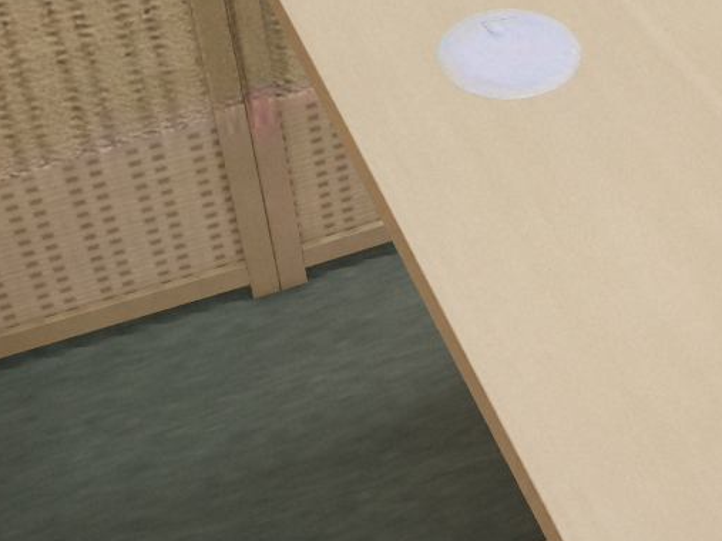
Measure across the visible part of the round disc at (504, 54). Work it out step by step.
Actual span ≈ 7.8 cm
Opposite edges: (435, 54), (580, 54)
Span in the image = 580 − 435 = 145 px
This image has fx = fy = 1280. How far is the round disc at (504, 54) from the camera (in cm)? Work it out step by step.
Distance = focal length × actual span ÷ span in the image = 1280 × 7.8 ÷ 145 = 68.9 cm
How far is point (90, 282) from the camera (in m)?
1.41
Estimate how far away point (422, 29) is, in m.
0.71
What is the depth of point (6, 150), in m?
1.26
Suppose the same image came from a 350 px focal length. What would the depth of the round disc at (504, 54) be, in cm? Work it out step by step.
Distance = focal length × actual span ÷ span in the image = 350 × 7.8 ÷ 145 = 18.8 cm
